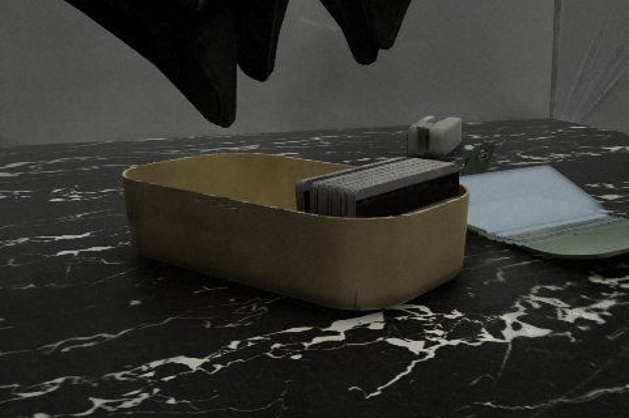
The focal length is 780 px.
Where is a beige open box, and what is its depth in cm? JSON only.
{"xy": [423, 250], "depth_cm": 35.2}
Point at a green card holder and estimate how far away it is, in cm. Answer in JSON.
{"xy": [578, 226], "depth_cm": 48.7}
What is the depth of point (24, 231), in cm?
46.9
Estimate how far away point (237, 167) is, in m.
0.49
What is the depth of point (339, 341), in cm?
31.6
